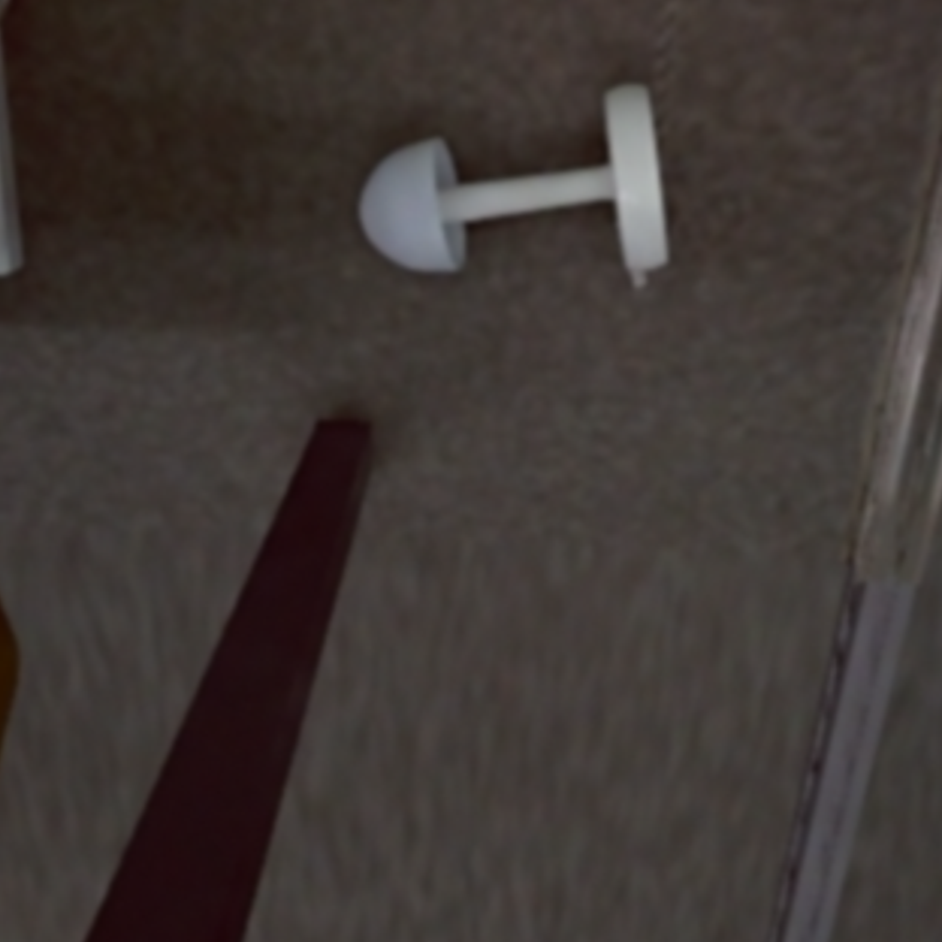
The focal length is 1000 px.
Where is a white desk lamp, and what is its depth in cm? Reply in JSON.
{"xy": [421, 215], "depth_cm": 63.4}
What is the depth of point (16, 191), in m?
0.710
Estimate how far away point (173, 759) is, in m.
0.412
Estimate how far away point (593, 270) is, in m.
0.737
